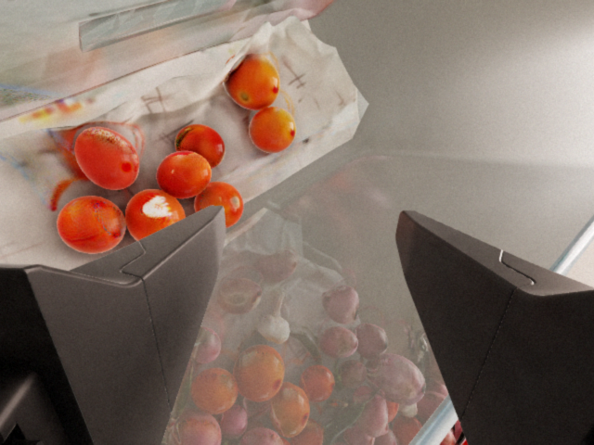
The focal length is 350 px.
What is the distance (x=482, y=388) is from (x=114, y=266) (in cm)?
7.5

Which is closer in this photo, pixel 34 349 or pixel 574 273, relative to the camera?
pixel 34 349

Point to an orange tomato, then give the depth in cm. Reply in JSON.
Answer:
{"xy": [254, 86], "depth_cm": 33.7}

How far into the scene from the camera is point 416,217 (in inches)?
4.01

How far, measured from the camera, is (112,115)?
0.279 m

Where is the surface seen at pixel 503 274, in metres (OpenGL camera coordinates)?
(0.038, -0.010, -0.067)

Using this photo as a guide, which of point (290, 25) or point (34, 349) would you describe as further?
point (290, 25)

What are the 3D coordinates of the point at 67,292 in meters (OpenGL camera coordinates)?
(-0.028, -0.009, -0.043)

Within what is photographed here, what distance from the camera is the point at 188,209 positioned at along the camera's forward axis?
0.348 meters

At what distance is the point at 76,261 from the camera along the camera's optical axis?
292 mm

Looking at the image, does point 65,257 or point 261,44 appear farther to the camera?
point 261,44

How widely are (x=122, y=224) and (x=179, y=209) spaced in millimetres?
48

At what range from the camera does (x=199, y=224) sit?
89 millimetres

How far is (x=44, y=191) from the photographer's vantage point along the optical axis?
0.285 metres

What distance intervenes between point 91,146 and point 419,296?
25.7 cm

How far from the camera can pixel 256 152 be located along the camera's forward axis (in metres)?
0.383

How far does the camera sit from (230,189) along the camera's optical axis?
0.332 m

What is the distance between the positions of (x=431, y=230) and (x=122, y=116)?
27.8 centimetres
